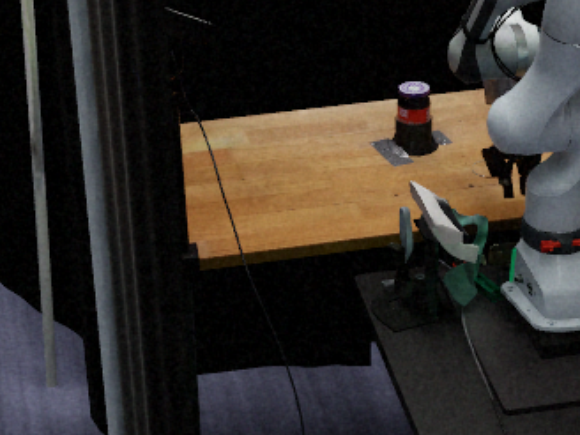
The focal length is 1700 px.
Could you estimate how far the dark jar at (411, 115) is from the camera?
359 centimetres
I need to know if pixel (554, 308) is closer than 200 centimetres to the camera. Reply YES or NO.
NO
What depth would a depth sensor at the camera report for pixel (393, 418)?
425 centimetres
How far does pixel (564, 398) sit from the dark jar at (411, 115)?
93 centimetres
Please identify which of pixel (188, 237) and pixel (30, 336) is nearest the camera.
Pixel (188, 237)
camera to pixel (552, 414) distance pls
282 centimetres
Judging from the image, how far is pixel (30, 336) from pixel (188, 237)?
148 centimetres
